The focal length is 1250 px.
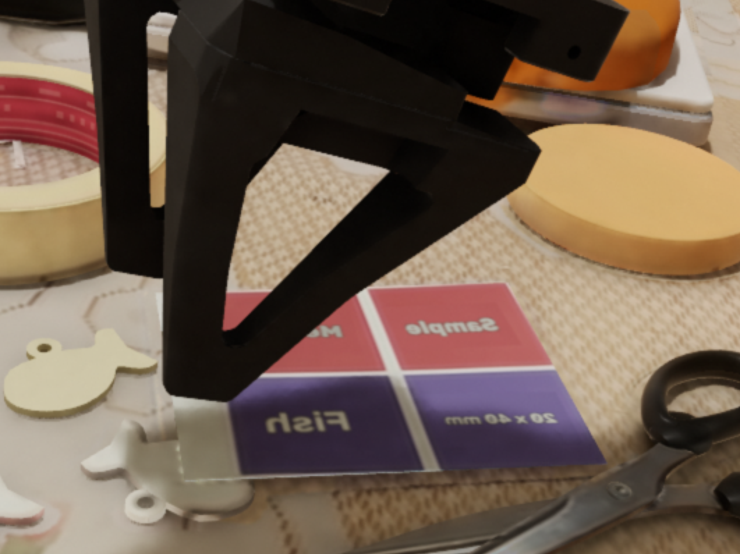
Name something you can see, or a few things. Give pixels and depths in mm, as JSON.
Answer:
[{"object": "scissors", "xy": [682, 439], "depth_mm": 329}, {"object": "round coaster", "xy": [684, 198], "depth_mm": 435}, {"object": "pale yellow fish-shaped tag", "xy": [35, 379], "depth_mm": 321}]

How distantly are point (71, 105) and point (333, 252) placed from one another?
22.2 centimetres

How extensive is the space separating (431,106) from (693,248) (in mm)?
229

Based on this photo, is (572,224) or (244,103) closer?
(244,103)

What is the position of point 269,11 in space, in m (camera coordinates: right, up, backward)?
(-0.015, 0.040, -0.184)

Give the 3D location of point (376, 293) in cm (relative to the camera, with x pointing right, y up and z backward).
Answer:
(0.2, -0.5, -38.0)

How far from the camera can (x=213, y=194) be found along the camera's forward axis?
205 mm

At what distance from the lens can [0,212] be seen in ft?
1.136

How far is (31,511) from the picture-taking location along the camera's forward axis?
0.281 metres

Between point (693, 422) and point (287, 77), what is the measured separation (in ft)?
0.610

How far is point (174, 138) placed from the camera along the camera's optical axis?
0.675 ft

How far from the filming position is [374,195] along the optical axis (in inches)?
9.20

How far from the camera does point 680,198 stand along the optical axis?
1.427ft

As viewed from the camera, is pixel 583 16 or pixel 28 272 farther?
pixel 28 272

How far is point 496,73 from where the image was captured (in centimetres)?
23.0

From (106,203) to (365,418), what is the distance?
0.320 feet

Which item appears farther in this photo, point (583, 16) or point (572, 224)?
point (572, 224)

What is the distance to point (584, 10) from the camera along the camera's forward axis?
20.0cm
